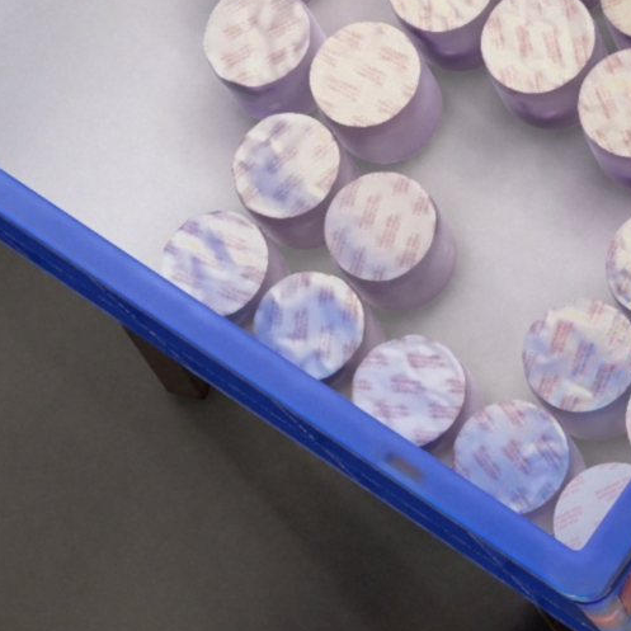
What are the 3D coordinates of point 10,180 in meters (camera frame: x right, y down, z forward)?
(-0.151, -0.067, 1.469)

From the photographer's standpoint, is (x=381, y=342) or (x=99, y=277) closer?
(x=99, y=277)

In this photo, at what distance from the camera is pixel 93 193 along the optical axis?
1.699 m

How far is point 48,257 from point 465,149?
0.796 ft

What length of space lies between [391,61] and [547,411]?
21.3 centimetres

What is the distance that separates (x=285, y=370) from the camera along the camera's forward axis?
1.403 m

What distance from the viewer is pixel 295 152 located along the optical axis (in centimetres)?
161.3

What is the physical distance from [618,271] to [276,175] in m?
0.199

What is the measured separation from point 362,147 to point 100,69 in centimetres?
18.0

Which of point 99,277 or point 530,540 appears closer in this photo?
point 530,540

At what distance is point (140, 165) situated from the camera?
1696mm

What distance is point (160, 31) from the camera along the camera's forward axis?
1719mm

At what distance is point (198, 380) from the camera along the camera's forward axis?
2345 mm

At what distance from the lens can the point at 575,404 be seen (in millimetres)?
1529

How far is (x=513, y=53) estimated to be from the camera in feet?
5.232

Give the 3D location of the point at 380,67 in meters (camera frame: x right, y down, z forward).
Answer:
(0.035, -0.134, 1.612)

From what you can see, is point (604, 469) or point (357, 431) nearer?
point (357, 431)

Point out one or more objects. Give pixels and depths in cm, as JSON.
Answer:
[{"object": "sealed jar", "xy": [366, 65], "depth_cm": 161.4}]
